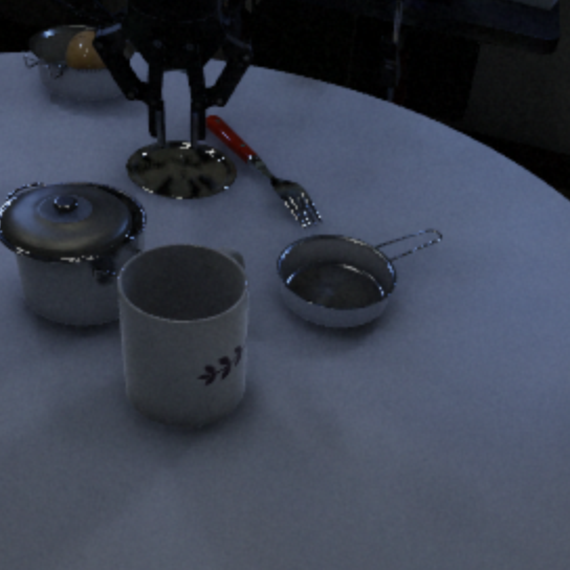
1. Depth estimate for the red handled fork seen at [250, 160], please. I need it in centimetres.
Depth: 84.0 centimetres.
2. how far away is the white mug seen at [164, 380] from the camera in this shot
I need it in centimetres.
55.6 centimetres.
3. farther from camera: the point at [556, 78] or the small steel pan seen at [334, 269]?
It's the point at [556, 78].
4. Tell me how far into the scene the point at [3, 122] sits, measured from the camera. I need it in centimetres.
Approximately 87.2 centimetres.
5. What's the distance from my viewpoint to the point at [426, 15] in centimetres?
The point at [426, 15] sits about 99.0 centimetres away.
